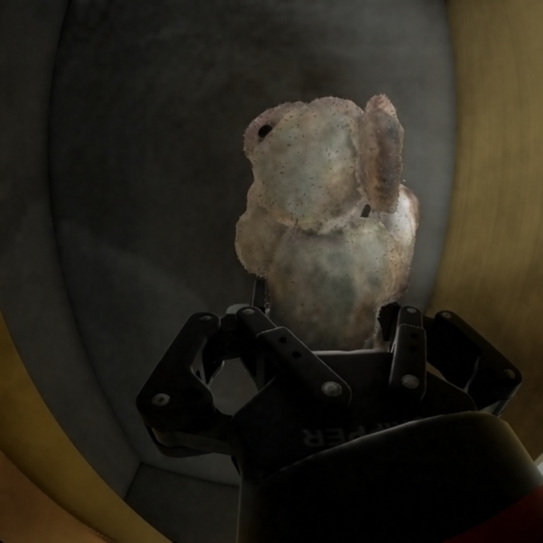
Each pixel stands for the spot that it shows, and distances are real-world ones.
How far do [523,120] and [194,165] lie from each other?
0.752ft

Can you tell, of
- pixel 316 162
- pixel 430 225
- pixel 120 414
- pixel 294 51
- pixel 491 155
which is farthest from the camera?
pixel 120 414

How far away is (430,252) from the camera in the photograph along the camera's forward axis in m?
0.198

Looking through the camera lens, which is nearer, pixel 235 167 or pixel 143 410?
pixel 143 410

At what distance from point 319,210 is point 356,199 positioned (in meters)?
0.014

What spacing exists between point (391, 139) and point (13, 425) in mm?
213

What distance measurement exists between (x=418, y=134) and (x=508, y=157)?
7.7 centimetres

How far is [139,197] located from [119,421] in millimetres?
359

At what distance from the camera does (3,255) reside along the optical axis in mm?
161

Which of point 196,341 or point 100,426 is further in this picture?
point 100,426

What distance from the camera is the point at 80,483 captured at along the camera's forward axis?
11.4 cm

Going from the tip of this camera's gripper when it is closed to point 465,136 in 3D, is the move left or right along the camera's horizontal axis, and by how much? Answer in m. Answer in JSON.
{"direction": "right", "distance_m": 0.118}

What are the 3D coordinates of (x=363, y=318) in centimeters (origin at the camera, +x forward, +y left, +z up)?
(10.7, -3.9, -2.0)

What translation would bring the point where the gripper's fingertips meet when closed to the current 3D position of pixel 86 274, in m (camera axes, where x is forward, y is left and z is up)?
(0.073, 0.229, 0.008)

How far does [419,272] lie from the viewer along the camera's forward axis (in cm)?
20.5

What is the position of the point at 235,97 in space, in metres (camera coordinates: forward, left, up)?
(0.172, 0.027, 0.131)

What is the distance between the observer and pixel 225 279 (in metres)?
0.226

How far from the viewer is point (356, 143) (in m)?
0.082

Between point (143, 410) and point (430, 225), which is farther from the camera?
point (430, 225)

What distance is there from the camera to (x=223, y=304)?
235mm

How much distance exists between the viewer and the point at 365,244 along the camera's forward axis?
10.9 cm

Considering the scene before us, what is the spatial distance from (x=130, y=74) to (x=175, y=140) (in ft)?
0.277

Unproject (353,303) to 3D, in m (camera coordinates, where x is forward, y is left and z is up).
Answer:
(0.105, -0.034, -0.013)

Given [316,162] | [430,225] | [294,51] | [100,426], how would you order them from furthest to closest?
1. [100,426]
2. [430,225]
3. [294,51]
4. [316,162]

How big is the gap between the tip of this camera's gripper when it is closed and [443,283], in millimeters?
116

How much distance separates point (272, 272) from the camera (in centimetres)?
13.2

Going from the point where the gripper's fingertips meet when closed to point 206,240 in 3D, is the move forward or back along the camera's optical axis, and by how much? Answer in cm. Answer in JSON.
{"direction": "forward", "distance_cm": 4.5}
